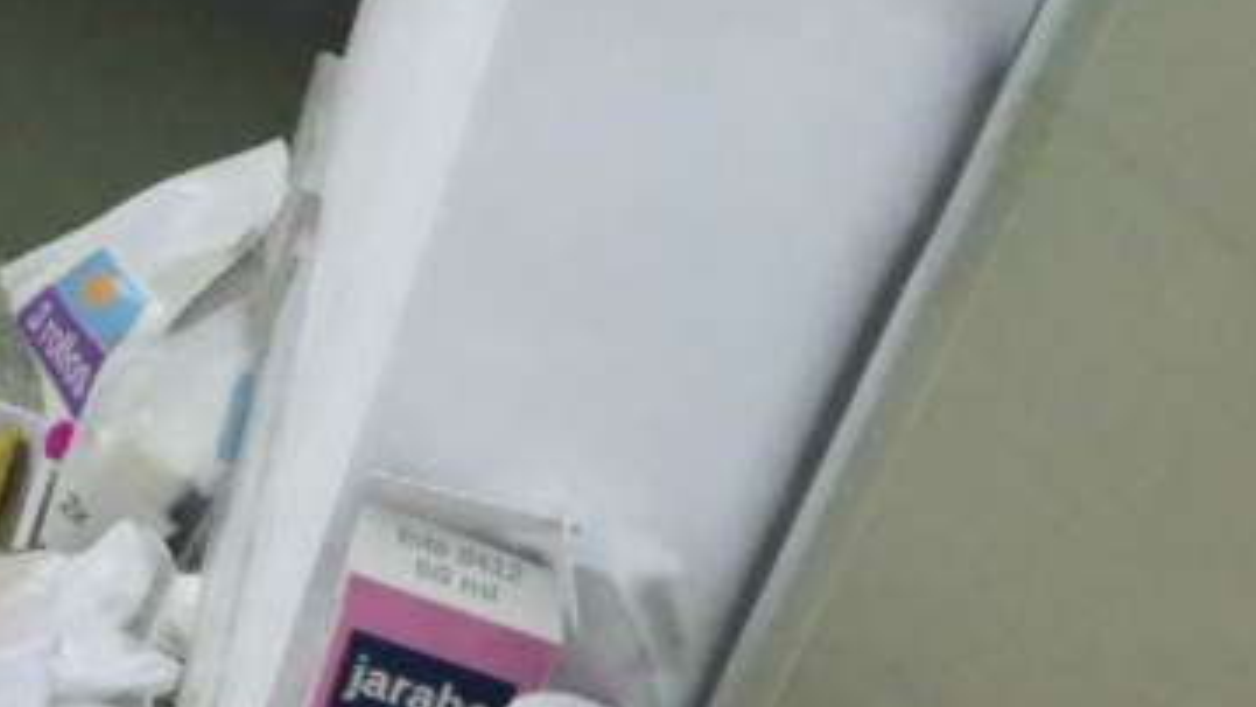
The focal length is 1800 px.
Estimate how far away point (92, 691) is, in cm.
59.2
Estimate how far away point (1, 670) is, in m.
0.58
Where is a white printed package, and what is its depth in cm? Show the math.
Position in the image: (180, 320)
Edge pixels: (14, 320), (258, 361)
Span in pixels = √((258 - 14)² + (361 - 320)²) = 247 px
Actual span ≈ 11.3 cm
Distance from the camera = focal length × actual span / span in pixels = 1800 × 11.3 / 247 = 82.3 cm
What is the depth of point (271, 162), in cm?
82.8
